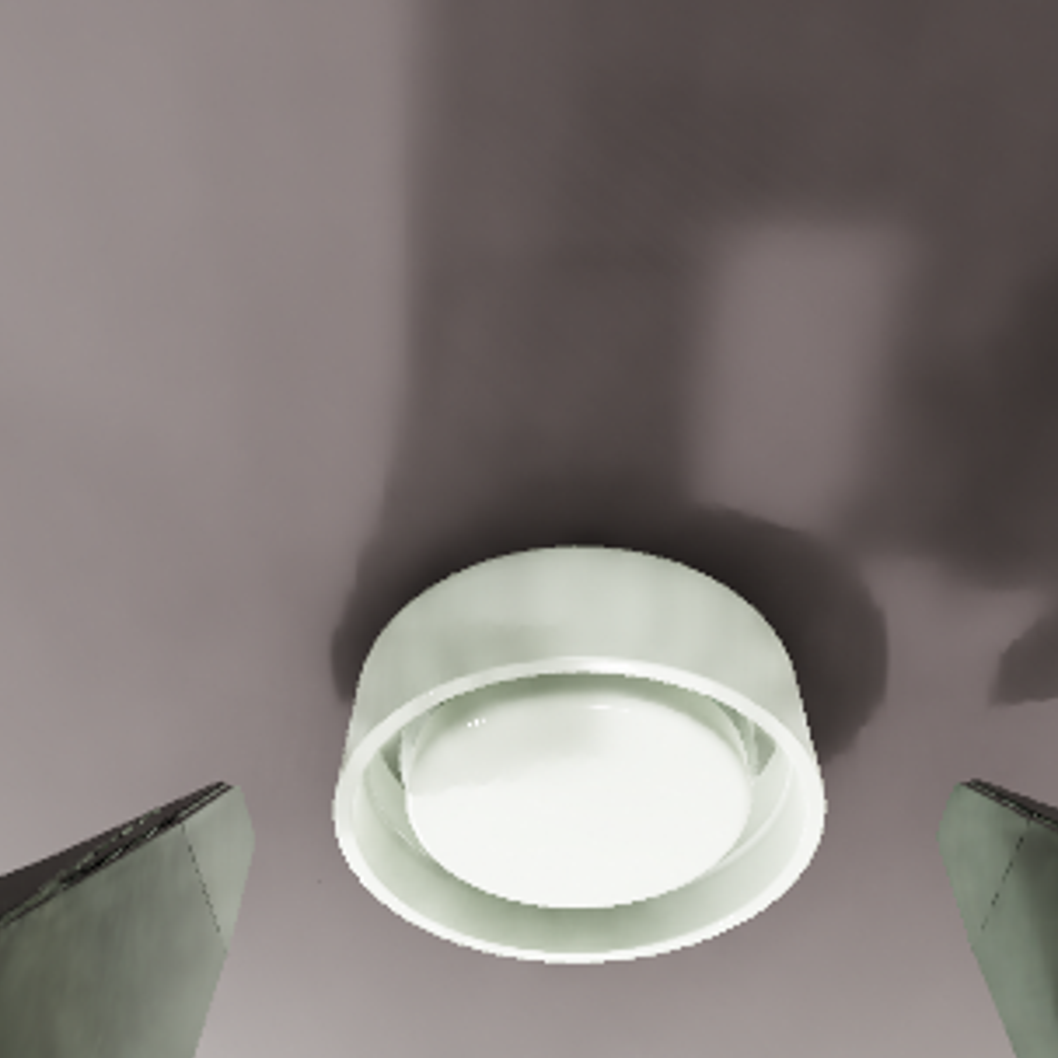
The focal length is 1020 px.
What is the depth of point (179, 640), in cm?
13.7
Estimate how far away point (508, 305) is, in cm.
10.9
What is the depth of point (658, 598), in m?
0.119
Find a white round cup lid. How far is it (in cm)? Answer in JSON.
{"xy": [511, 811], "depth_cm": 12.8}
